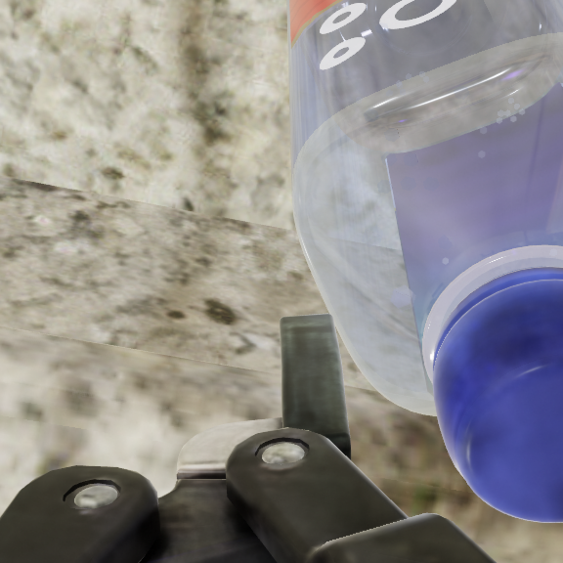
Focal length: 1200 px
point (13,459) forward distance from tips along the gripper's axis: 53 mm
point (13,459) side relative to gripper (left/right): left
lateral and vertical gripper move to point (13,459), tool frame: left by 88 mm, then down by 48 mm
